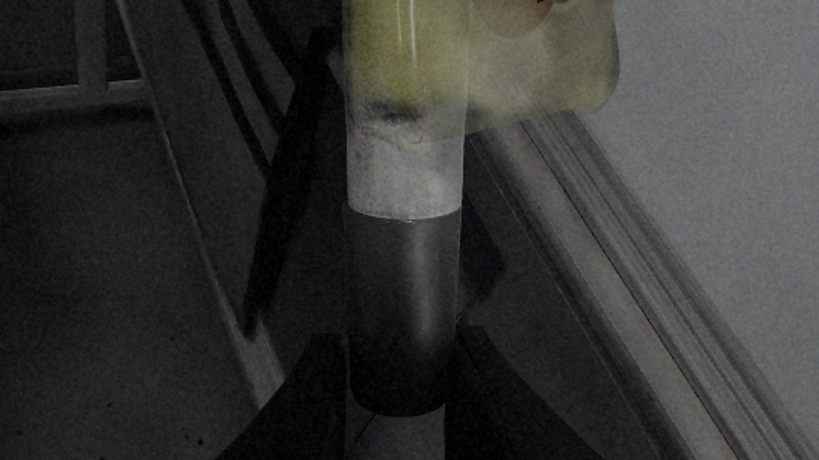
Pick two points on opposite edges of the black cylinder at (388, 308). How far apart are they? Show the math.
Physical size: about 1.5 cm
Endpoints: (346, 306), (455, 312)
Size in the image = sqrt((455 - 346)^2 + (312 - 306)^2) = 109 px
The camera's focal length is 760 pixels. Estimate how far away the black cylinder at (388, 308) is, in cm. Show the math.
Distance = focal length * physical size / size in the image = 760 * 1.5 / 109 = 10.5 cm
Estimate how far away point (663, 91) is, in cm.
15.2
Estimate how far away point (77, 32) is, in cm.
99.7
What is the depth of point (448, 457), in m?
0.11
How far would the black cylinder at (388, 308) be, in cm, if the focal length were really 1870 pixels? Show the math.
Distance = focal length * physical size / size in the image = 1870 * 1.5 / 109 = 25.7 cm
